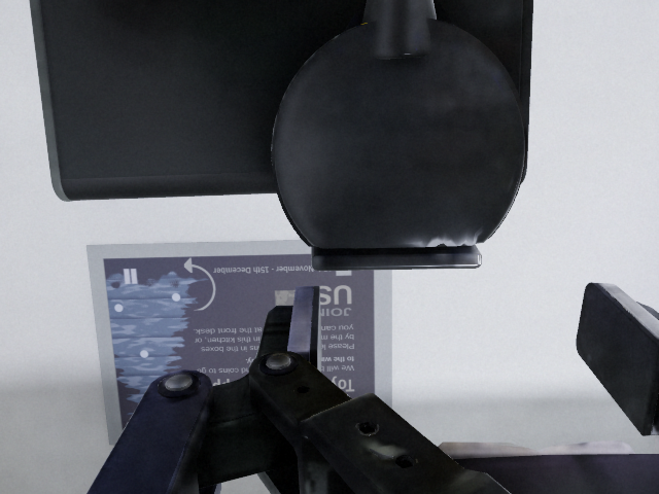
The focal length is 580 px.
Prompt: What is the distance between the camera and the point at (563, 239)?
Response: Looks like 60.3 centimetres.

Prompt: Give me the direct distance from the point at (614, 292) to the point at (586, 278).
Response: Roughly 50.7 centimetres in a straight line.

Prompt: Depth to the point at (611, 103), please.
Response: 57.3 centimetres from the camera.

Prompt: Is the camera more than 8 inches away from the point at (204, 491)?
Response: no

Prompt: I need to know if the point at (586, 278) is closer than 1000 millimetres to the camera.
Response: yes

